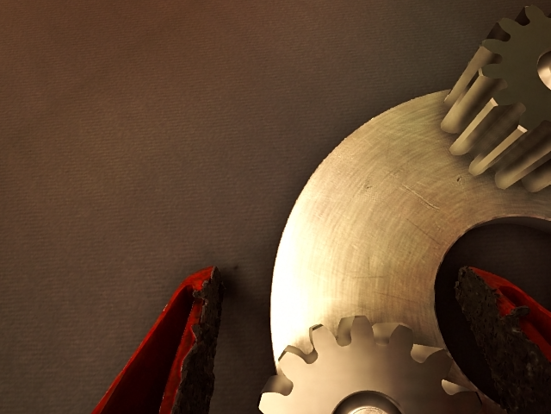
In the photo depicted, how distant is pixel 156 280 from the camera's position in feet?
0.36

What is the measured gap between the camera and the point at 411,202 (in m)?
0.10

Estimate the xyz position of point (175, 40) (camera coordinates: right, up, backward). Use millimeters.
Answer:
(-38, 64, -137)

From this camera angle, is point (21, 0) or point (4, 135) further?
point (21, 0)

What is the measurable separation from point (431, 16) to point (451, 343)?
0.11 metres

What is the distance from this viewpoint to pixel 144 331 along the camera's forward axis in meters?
0.10

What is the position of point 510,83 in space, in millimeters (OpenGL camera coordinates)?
(55, 29, -84)

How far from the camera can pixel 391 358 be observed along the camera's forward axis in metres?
0.07

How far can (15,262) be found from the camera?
4.45 inches

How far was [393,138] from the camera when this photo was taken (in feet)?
0.36

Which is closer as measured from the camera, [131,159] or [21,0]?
[131,159]

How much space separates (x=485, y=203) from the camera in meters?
0.10

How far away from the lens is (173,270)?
10.9cm

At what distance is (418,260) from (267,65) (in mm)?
85

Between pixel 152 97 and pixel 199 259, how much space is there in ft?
0.20

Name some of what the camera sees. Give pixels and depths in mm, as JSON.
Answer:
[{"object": "silver gear", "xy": [508, 87], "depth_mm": 84}]

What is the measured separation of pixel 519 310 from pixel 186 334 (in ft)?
0.22

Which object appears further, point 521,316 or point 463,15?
point 463,15
